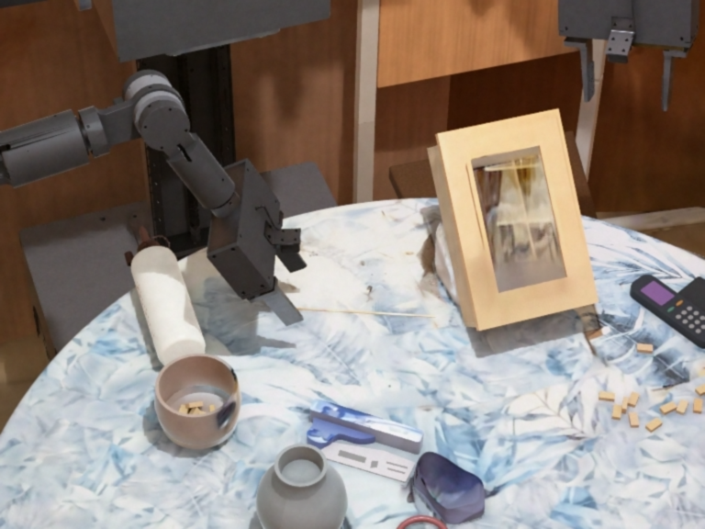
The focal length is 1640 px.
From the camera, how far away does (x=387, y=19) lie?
8.639 feet

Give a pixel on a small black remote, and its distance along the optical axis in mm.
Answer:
(643,287), 2161 mm

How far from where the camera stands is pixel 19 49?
264.1 cm

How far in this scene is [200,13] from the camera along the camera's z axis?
81.83 inches

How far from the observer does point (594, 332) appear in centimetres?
212.5

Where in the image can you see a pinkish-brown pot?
[185,379]

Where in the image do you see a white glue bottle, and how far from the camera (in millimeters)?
(155, 278), 2100 millimeters

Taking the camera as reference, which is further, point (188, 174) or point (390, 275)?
point (390, 275)

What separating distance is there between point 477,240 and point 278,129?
101.7cm

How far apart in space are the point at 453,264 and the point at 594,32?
1.214 feet

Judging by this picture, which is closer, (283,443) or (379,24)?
(283,443)

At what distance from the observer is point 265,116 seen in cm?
295.3

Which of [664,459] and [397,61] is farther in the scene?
[397,61]

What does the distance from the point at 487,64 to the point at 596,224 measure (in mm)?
559

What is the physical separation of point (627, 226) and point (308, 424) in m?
1.43

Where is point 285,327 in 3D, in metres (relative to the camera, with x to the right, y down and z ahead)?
(-0.087, 0.081, 2.125)

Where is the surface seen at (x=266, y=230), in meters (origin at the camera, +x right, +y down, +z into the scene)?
(-0.105, -0.042, 2.006)

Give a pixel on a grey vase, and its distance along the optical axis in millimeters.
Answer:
[322,499], 1823 millimeters

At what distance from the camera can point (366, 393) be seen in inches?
80.68

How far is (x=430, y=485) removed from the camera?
1926mm

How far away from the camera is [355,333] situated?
211.8 centimetres
